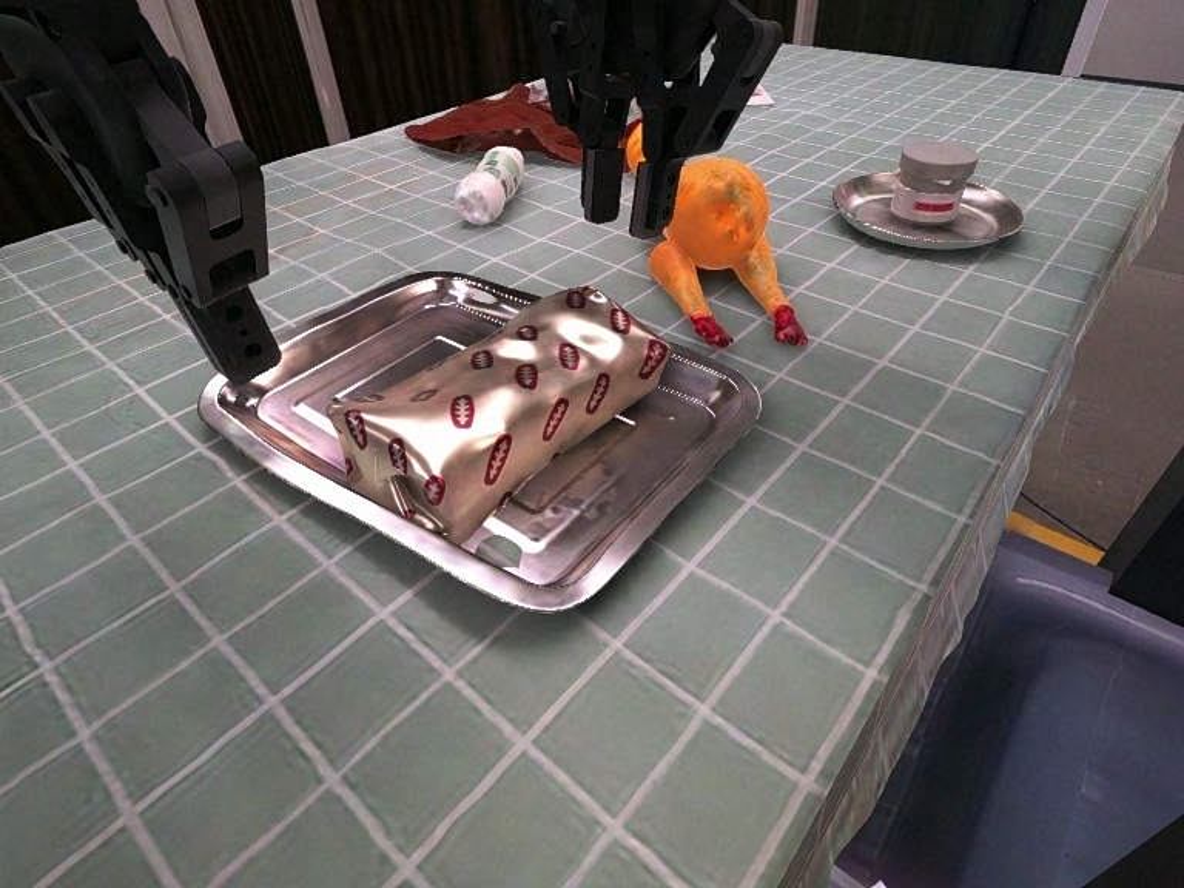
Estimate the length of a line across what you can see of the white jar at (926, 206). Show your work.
Actual size ~ 3.3 cm
Edge pixels: (925, 224), (930, 179)
Size in the image = sqrt((930 - 925)**2 + (224 - 179)**2) = 45 px
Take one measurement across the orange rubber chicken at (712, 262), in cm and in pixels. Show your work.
Actual size ~ 7.9 cm
Edge pixels: (655, 278), (770, 247)
Size in the image = sqrt((770 - 655)**2 + (278 - 247)**2) = 119 px
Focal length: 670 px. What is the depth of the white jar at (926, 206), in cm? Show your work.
Depth = focal length * actual size / size in the image = 670 * 3.3 / 45 = 49.1 cm
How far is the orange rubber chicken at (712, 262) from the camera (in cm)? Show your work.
Depth = focal length * actual size / size in the image = 670 * 7.9 / 119 = 44.5 cm
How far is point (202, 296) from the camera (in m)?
0.21
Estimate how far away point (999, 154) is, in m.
0.64
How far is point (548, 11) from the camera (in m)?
0.33
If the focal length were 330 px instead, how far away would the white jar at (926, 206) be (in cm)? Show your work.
Depth = focal length * actual size / size in the image = 330 * 3.3 / 45 = 24.2 cm
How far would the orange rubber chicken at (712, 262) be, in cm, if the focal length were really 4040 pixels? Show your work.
Depth = focal length * actual size / size in the image = 4040 * 7.9 / 119 = 268.2 cm
